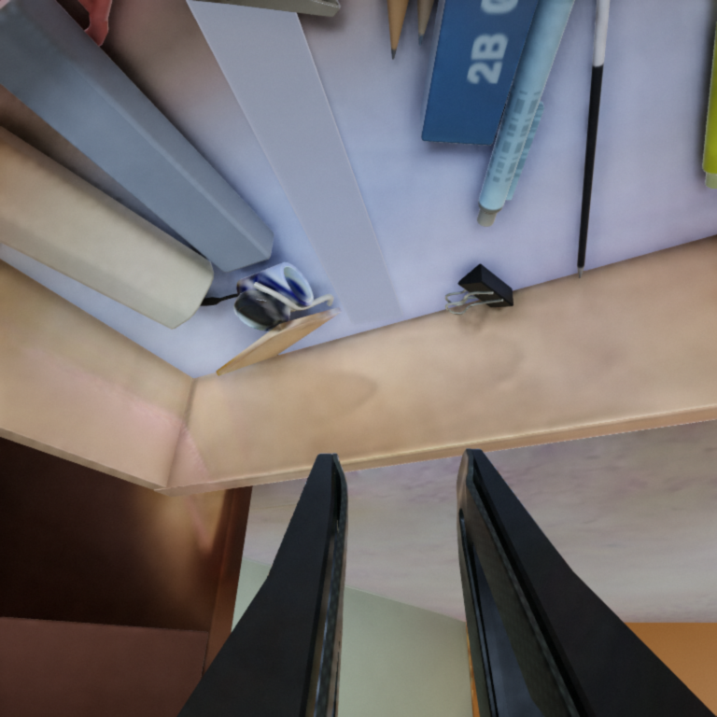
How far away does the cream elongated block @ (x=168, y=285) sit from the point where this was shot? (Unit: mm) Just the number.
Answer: 193
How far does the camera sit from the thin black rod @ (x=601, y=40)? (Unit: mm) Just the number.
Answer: 135
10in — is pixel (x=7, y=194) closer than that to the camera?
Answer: yep
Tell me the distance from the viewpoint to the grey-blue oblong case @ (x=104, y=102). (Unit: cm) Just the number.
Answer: 13.9
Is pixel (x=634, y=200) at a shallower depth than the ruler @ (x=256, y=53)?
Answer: nope
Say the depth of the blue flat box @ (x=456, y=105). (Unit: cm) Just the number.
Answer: 14.1
